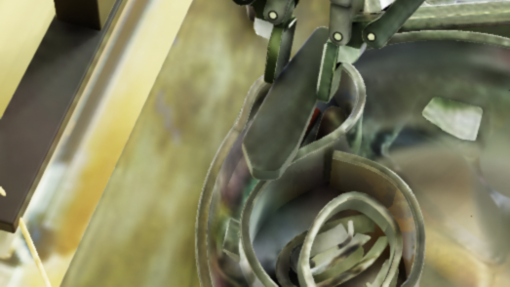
Query: how wide the white green flat chip at x=459, y=117 is, in centimetres?
Result: 2.1
Query: The length of the white green flat chip at x=459, y=117 is what, in centimetres?
Result: 3.6
